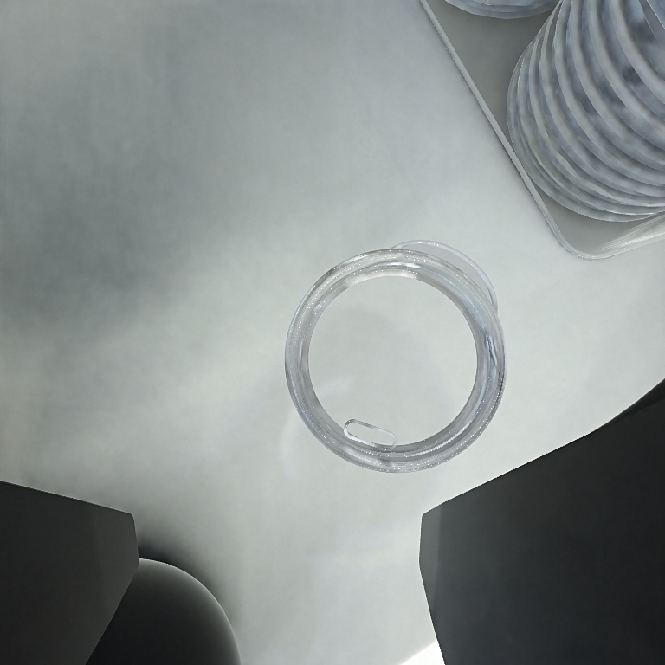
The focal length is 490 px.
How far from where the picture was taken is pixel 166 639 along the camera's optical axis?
0.126m

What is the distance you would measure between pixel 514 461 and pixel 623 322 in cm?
7.2

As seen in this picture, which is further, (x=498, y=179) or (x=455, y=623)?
(x=498, y=179)

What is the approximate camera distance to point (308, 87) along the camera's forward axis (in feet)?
0.668

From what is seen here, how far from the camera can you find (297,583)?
0.187 metres

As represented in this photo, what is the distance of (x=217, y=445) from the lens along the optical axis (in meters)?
0.190

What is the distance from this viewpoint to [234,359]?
193 mm

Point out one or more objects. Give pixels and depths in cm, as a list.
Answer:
- clear plastic ring [428, 351]: 18.4 cm

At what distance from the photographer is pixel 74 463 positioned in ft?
0.617

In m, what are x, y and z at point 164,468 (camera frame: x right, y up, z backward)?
(-0.065, -0.053, -0.189)

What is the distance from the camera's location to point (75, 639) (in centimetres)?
7.3

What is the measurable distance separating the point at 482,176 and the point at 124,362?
0.163m

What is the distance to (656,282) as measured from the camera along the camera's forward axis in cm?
20.1

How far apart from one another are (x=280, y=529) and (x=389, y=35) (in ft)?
0.678

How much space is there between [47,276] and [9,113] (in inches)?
2.73

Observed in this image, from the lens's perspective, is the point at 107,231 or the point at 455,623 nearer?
the point at 455,623

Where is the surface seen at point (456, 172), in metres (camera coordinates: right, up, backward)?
(0.051, 0.066, -0.202)
